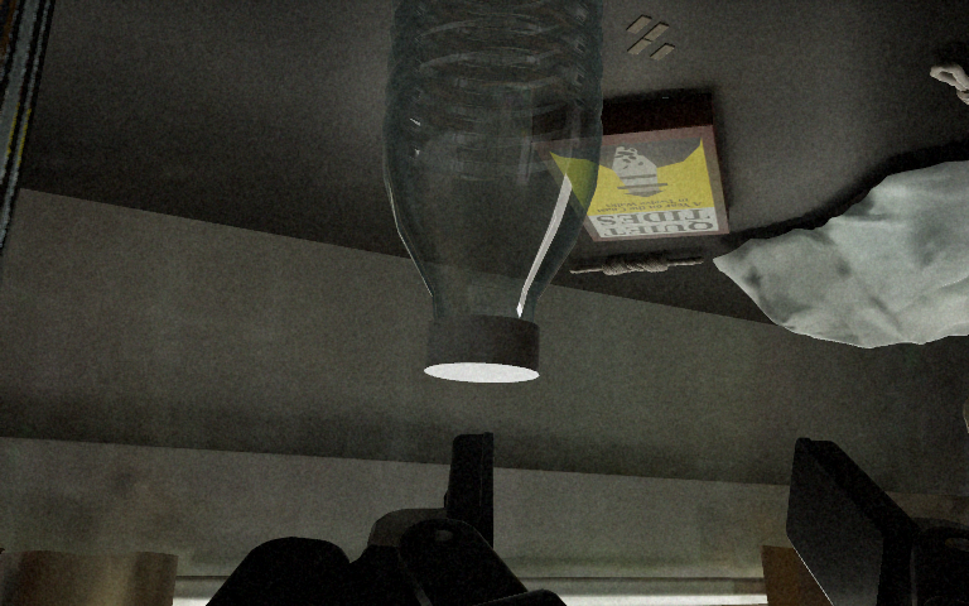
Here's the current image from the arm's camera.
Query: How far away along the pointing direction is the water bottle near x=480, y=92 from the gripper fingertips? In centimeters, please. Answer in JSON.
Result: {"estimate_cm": 5.5}
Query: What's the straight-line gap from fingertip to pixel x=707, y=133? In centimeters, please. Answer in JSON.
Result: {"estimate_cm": 34.8}
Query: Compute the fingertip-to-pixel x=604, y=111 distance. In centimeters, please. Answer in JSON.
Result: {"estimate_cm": 35.5}
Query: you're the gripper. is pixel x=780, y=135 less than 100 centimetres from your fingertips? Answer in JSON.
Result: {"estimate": true}
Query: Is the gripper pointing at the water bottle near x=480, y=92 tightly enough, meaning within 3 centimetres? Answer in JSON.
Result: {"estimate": false}
